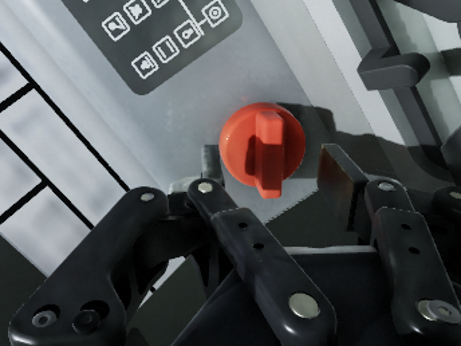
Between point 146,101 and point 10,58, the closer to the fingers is point 146,101.
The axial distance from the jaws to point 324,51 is 1.0 centimeters.
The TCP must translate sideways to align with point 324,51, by 2.3 centimeters right.
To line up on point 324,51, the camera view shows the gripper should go up.
